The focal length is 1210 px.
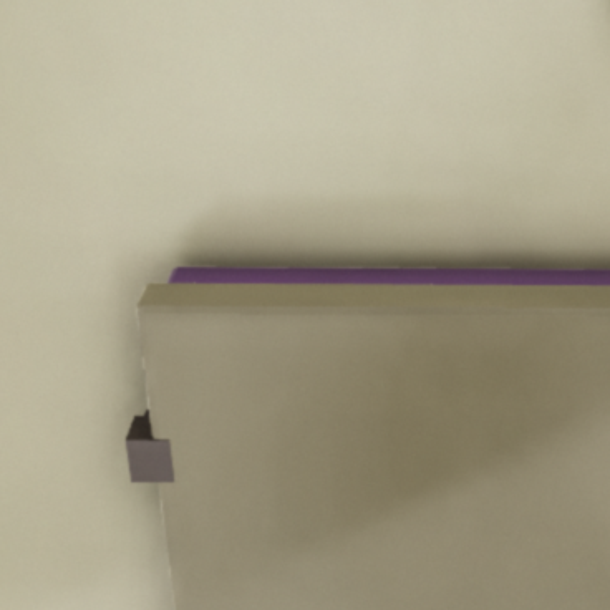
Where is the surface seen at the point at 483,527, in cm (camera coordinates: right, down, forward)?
(1.9, 2.4, 12.8)

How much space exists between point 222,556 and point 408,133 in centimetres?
4.9

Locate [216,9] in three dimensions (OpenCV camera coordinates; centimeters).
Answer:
(-0.8, -2.7, 11.6)

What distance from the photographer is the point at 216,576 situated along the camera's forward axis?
133 mm

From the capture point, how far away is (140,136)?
0.401 ft

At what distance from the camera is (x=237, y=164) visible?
0.402 ft

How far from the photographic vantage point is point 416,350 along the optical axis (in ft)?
0.389

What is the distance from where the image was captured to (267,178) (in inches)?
4.84

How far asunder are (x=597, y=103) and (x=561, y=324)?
0.021 m

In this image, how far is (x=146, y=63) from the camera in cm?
11.9

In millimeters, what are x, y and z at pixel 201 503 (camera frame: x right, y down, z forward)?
(-11, 21, 129)

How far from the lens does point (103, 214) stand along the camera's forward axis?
12.6cm

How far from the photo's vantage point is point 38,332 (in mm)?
133

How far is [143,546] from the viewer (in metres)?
0.145
